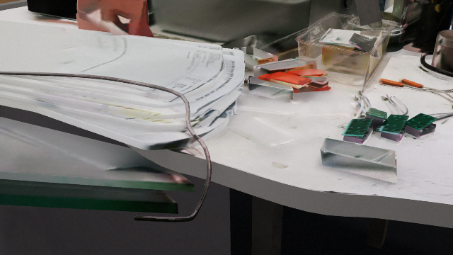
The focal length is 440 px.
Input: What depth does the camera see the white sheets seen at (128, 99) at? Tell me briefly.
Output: About 50.8 cm.
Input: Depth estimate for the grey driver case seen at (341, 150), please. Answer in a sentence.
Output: I'd estimate 44.5 cm.
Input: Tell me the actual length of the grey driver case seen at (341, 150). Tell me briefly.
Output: Probably 7.5 cm.
